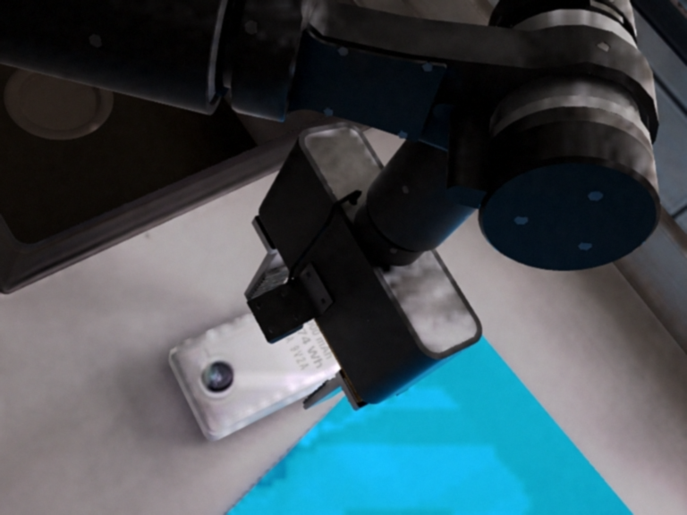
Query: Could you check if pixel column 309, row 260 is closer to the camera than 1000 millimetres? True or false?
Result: True.
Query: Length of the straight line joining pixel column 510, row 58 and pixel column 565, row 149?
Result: Roughly 43 millimetres.
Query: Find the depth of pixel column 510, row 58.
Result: Roughly 241 millimetres.
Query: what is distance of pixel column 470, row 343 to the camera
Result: Roughly 383 millimetres.
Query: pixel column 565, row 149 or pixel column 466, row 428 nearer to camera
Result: Pixel column 565, row 149.
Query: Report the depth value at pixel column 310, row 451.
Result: Roughly 515 millimetres.
